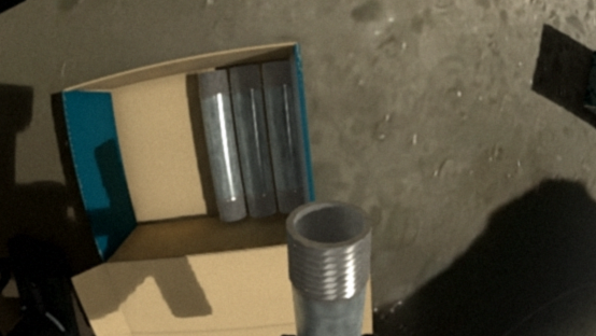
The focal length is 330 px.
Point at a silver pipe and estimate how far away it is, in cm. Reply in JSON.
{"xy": [317, 266], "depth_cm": 6.7}
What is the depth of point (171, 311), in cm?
18.3
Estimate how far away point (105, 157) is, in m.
0.183
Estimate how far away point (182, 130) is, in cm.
21.2
